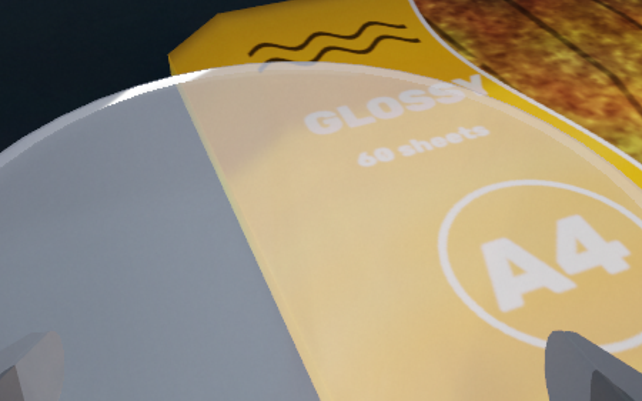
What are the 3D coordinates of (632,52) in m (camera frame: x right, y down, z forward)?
(0.131, -0.062, 0.294)

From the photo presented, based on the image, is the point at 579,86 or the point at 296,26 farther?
the point at 296,26

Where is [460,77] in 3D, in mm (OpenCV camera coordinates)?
(55, -49, 279)

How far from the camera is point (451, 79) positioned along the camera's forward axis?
0.278 meters

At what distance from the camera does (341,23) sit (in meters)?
0.310

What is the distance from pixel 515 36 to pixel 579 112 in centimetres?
5.7

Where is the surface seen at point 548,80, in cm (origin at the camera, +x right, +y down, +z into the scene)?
(9.0, -4.7, 27.7)

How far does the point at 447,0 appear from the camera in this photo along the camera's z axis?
12.87 inches

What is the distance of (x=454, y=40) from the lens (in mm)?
300

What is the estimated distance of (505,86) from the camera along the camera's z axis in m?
0.274

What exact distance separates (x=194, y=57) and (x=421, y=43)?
0.099 meters

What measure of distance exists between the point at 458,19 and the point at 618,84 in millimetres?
76

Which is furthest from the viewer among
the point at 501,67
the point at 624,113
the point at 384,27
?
the point at 384,27

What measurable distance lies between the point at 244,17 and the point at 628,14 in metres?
0.174

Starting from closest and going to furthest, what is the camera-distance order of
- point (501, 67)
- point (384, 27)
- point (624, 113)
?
point (624, 113), point (501, 67), point (384, 27)

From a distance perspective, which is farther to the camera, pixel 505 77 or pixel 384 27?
pixel 384 27

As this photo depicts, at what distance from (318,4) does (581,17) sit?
119 mm

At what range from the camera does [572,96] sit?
27.0cm

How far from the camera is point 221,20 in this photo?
0.312 m

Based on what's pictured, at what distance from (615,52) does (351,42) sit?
0.363 feet

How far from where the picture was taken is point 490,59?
11.38 inches

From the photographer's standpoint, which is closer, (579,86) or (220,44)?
(579,86)

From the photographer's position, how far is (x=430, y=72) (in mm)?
282
